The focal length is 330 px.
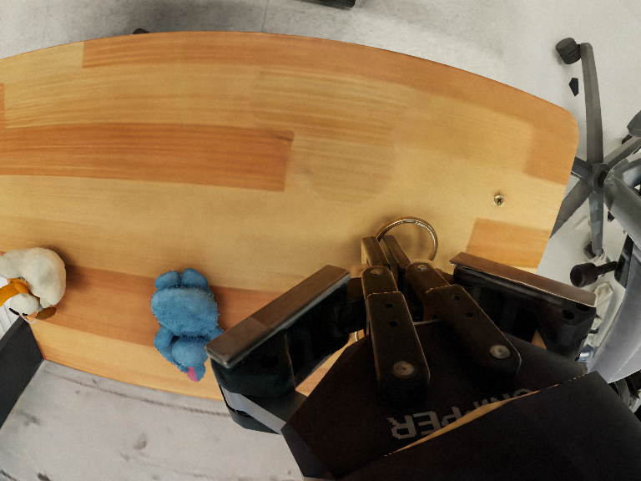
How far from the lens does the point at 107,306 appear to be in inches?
7.41

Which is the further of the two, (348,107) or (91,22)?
(91,22)

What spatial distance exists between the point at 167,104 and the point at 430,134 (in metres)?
0.131

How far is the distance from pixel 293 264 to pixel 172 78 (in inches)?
4.60

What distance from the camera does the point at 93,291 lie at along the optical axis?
0.182 meters

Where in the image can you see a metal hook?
[412, 220]

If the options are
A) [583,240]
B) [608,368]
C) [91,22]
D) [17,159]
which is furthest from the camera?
[583,240]

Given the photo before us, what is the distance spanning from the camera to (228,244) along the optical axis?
0.568ft

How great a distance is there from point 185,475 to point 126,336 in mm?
106

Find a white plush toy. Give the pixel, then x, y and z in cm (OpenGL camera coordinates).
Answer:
(40,284), at (-16.9, -2.6, -14.6)

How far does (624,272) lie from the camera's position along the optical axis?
0.462 m

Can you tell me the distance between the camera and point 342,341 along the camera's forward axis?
4.80 inches

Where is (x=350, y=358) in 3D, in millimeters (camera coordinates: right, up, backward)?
(8, -32, -86)

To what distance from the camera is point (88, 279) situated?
0.178 metres

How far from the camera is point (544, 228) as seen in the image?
17.9 centimetres

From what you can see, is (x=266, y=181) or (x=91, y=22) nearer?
(x=266, y=181)

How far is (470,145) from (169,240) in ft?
0.561

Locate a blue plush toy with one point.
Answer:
(190, 318)

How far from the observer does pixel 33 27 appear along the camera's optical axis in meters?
0.503

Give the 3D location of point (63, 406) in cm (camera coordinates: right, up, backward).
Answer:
(-20.4, -13.1, -18.1)
